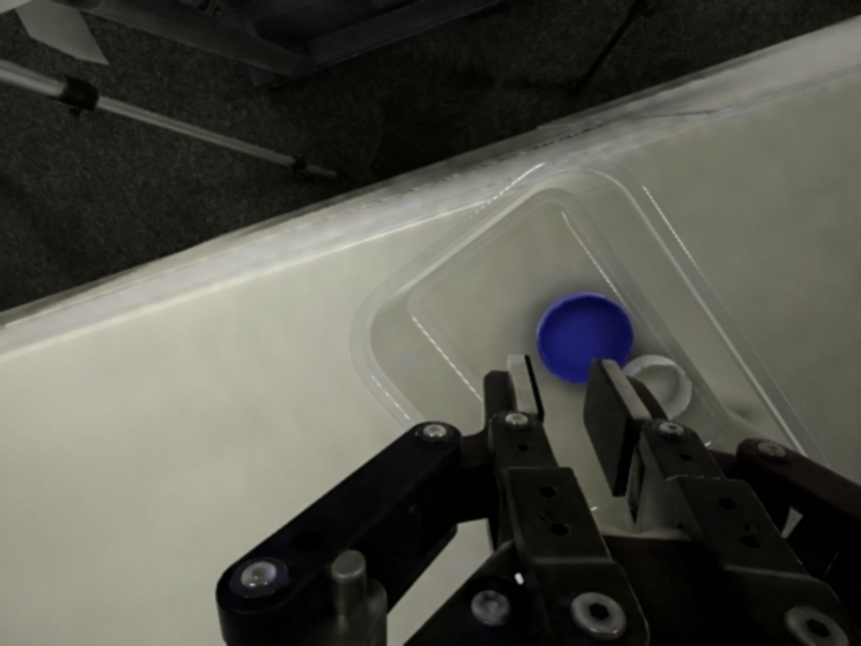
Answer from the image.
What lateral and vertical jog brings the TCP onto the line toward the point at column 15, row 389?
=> Left: 10 in; down: 2 in.
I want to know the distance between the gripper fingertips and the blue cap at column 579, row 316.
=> 3 in.
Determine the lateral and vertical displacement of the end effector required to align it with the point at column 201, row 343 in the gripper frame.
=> Left: 6 in; down: 1 in.
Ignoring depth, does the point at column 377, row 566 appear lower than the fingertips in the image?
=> Yes.
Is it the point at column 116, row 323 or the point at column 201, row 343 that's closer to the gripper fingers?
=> The point at column 201, row 343.
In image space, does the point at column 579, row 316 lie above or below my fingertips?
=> Above.
